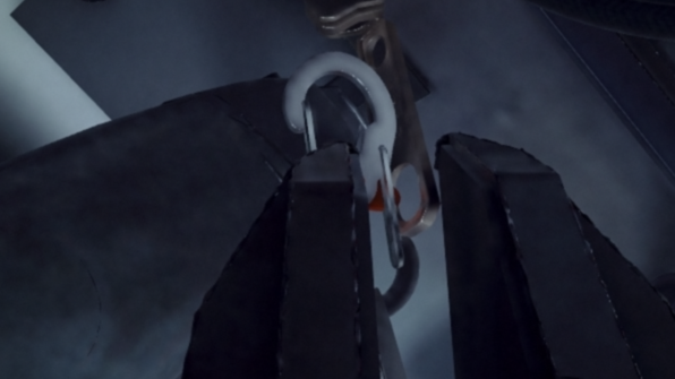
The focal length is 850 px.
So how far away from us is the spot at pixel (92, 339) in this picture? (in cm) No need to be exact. 25 cm.
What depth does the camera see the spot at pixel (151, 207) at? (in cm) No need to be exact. 29 cm.
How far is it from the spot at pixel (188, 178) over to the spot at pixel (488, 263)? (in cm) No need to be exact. 24 cm.
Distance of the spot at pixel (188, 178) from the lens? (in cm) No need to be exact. 31 cm.
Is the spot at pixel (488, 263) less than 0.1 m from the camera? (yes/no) Yes.
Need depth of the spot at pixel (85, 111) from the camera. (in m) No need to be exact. 0.90 m.
